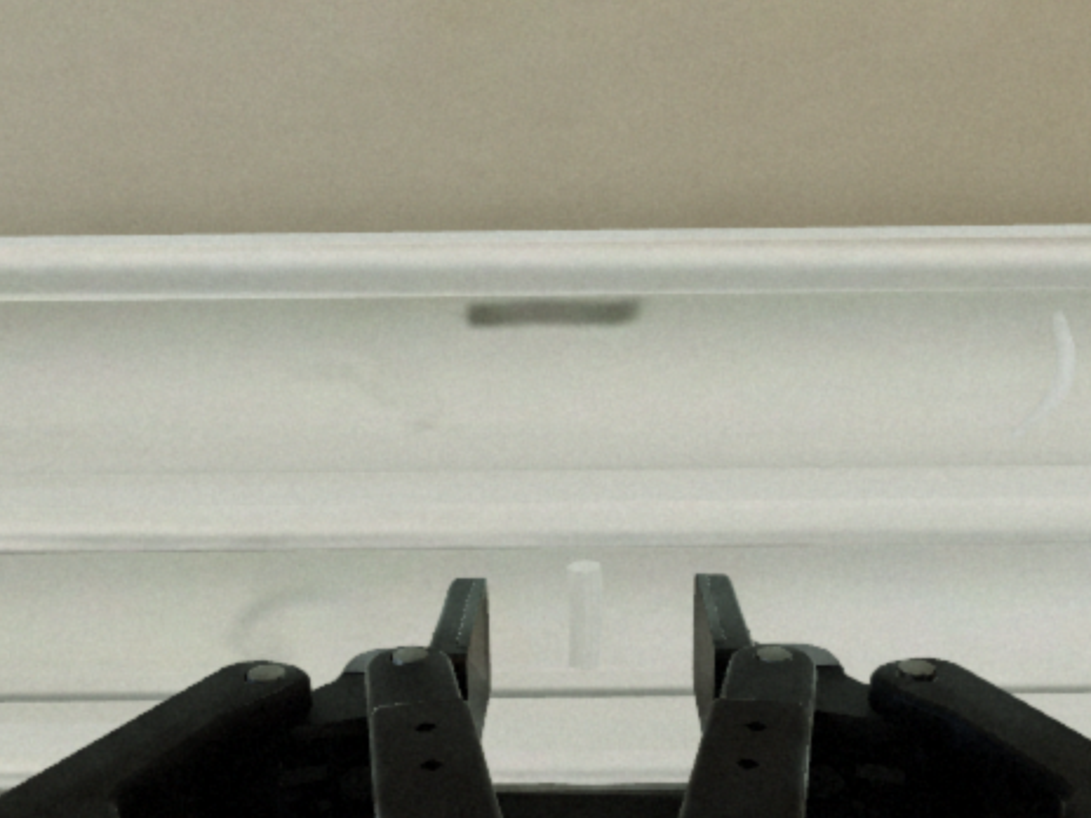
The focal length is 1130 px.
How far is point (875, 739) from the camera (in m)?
0.146
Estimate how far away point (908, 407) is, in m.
0.201
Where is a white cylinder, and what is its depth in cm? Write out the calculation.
Pixel: (586, 607)
Edge pixels: (583, 559), (586, 669)
Apparent span = sqrt((586 - 583)**2 + (669 - 559)**2) = 110 px
Actual span ~ 2.1 cm
Depth = focal length * actual span / apparent span = 1130 * 2.1 / 110 = 21.6 cm
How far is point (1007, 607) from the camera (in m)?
0.211
